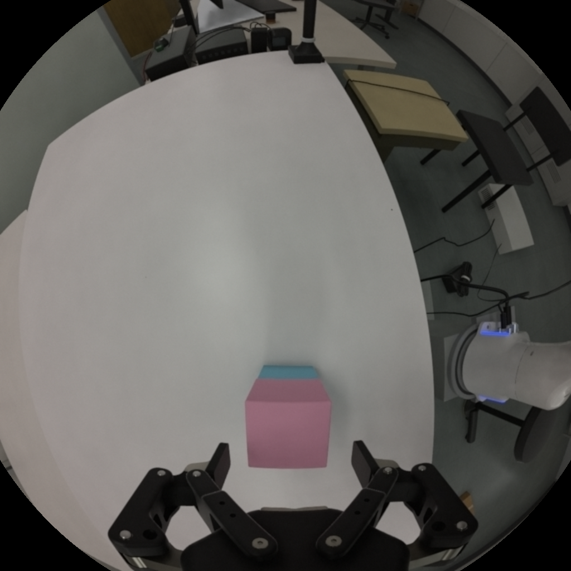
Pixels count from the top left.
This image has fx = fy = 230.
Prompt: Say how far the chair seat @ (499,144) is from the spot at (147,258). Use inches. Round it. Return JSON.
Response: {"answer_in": 59}

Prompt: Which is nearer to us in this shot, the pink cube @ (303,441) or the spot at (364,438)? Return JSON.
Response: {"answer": "pink cube @ (303,441)"}

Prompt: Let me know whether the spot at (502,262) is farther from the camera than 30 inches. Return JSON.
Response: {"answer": true}

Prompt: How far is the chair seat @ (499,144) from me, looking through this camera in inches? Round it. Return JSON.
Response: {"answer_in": 25}

